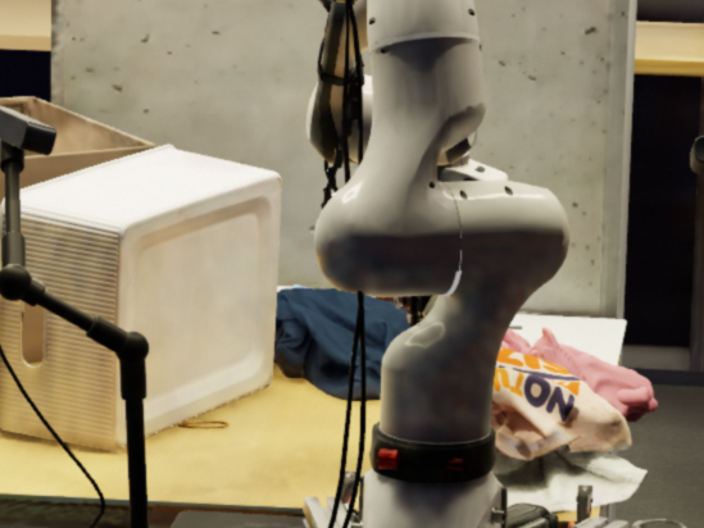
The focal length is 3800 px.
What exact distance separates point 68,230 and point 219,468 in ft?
1.059

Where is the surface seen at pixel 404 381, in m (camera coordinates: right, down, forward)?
(0.051, 0.115, 3.710)

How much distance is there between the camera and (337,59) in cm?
409.0

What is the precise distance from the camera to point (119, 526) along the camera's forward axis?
4.215 m

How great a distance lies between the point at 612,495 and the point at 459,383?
1.920 feet

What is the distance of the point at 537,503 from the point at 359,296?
604mm

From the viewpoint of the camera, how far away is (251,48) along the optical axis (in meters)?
5.013

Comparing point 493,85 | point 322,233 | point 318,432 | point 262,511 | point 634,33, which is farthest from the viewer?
point 634,33

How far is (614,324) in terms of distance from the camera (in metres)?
5.009

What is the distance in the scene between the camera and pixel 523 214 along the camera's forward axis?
3.695 meters

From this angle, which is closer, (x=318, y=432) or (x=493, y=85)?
(x=318, y=432)

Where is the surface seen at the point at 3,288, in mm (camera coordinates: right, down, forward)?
(-356, 26, 3878)

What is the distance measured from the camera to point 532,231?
12.125 ft

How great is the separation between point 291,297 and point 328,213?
3.760 ft

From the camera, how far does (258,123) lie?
16.518 feet

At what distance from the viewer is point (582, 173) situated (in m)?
5.009

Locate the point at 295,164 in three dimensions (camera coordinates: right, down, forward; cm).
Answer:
(-7.5, -13.2, 504.3)

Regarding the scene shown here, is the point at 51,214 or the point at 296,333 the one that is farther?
the point at 296,333

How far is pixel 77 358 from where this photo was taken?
4.372m

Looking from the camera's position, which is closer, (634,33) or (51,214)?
(51,214)

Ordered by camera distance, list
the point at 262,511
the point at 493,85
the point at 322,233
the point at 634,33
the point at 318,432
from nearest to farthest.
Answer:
1. the point at 322,233
2. the point at 262,511
3. the point at 318,432
4. the point at 493,85
5. the point at 634,33

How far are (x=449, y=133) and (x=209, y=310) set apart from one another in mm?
903

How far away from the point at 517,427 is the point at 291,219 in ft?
2.945
